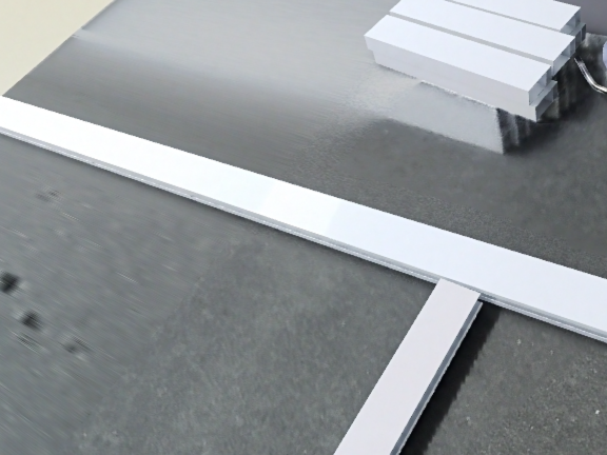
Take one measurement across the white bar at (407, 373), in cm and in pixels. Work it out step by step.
Actual size ≈ 7.8 cm
Edges: (390, 363), (435, 390)
Apparent size = √((435 - 390)² + (390 - 363)²) = 52 px
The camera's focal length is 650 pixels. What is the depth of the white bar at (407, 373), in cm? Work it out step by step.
Distance from the camera = focal length × actual size / apparent size = 650 × 7.8 / 52 = 97.5 cm
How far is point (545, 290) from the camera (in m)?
1.006
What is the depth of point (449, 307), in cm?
102.7
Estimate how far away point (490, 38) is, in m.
1.341
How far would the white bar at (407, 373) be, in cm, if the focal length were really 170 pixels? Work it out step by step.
Distance from the camera = focal length × actual size / apparent size = 170 × 7.8 / 52 = 25.5 cm
